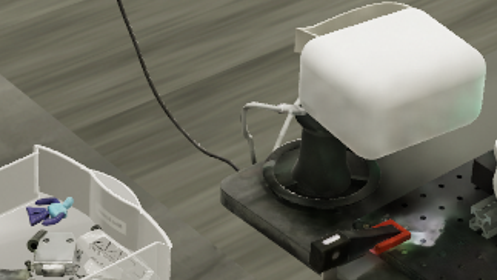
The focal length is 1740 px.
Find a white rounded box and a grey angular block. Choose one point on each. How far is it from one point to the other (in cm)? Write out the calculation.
White rounded box: pixel (386, 79), depth ≈ 158.8 cm
Grey angular block: pixel (56, 259), depth ≈ 129.0 cm
Gap across the image ≈ 27.2 cm
Depth gap = 158.8 - 129.0 = 29.8 cm
Total distance = sqrt(gap across the image^2 + depth gap^2) = sqrt(27.2^2 + 29.8^2) = 40.3 cm
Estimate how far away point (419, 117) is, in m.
1.615
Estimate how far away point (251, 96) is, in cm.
315.5
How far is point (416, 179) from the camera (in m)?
1.737
